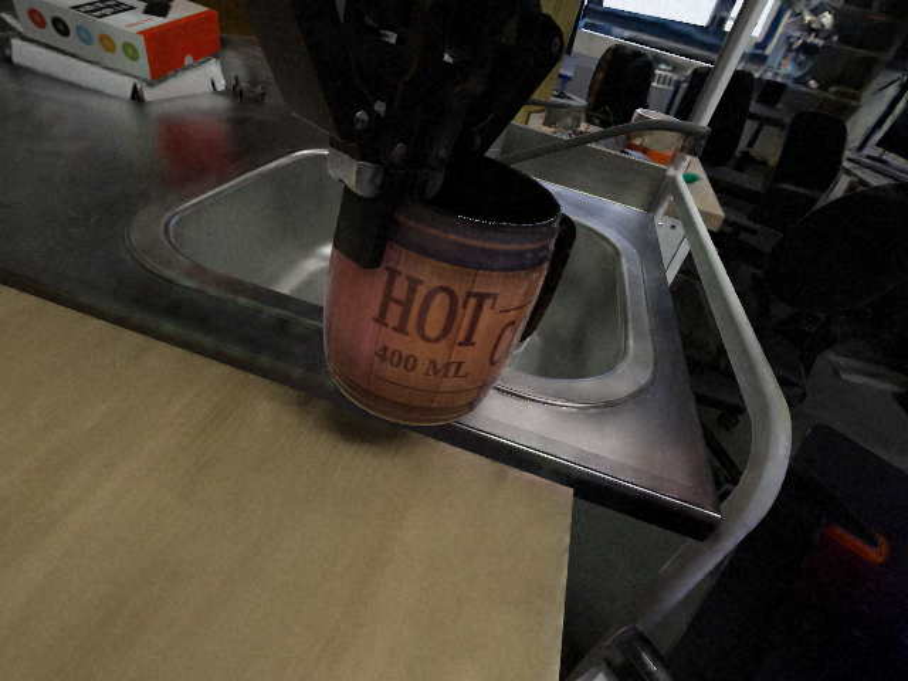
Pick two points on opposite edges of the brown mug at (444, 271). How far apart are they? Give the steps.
Physical span ≈ 13.2 cm
Endpoints: (350, 399), (520, 170)
Span in pixels = √((520 − 350)² + (399 − 170)²) = 285 px
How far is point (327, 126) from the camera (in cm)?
13.9
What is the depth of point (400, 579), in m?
0.22
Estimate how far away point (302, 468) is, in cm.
25.1
